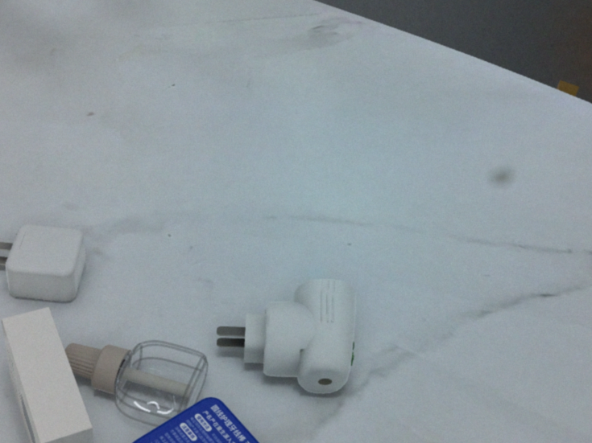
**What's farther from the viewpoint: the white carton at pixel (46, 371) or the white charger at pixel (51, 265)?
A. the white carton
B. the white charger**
B.

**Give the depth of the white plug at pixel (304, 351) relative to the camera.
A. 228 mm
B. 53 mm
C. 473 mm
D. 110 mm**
C.

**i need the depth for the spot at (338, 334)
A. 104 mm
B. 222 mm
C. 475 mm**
C.

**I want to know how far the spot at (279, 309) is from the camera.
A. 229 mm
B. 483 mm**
B.

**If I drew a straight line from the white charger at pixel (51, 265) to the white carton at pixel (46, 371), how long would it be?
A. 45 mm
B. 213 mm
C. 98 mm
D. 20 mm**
C.

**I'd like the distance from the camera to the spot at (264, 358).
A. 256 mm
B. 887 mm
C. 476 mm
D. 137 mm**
C.

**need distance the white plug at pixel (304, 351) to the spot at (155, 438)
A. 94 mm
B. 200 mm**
A.

